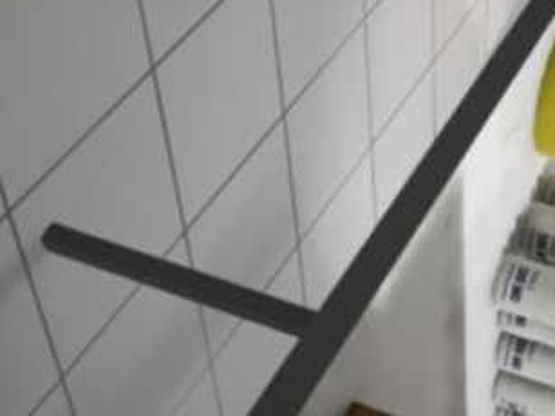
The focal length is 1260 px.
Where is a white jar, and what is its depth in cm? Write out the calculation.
Pixel: (526, 275)
Edges: (527, 317), (544, 264)
Span in the image = sqrt((544 - 527)**2 + (317 - 264)**2) = 56 px
True span ~ 3.8 cm
Distance = focal length * true span / span in the image = 1260 * 3.8 / 56 = 85.5 cm
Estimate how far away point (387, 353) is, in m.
0.69
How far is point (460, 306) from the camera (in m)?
0.81
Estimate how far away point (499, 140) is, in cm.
78.5
